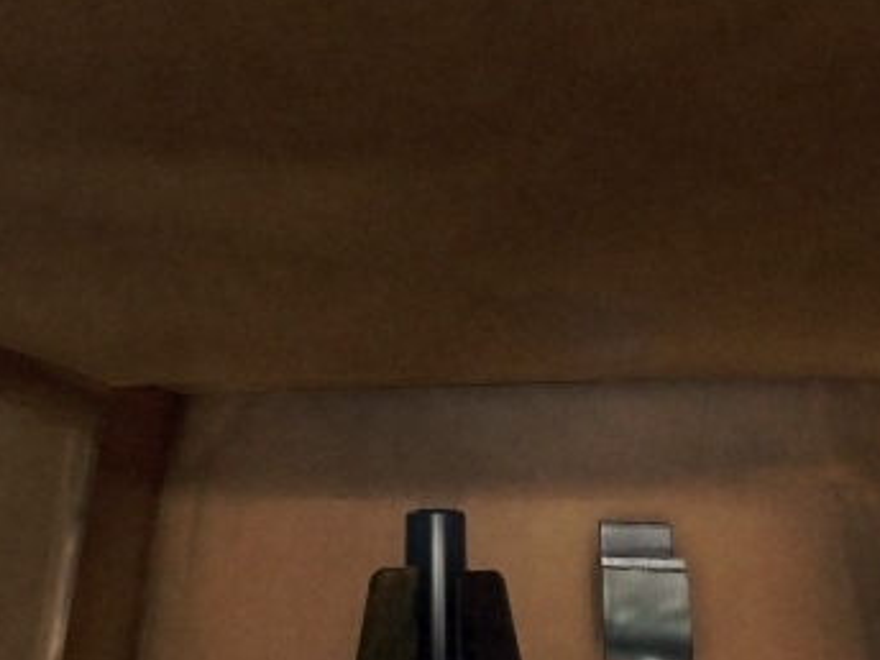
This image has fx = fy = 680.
Ignoring sideways offset, the metal bracket located at (640,630) is ahead of the fingertips along the approach axis by 13.5 cm.
With respect to the gripper tips, the lateral displacement of the metal bracket located at (640,630) is 7.6 cm right.
In my own camera frame, to point at the metal bracket located at (640,630) I have to go down.
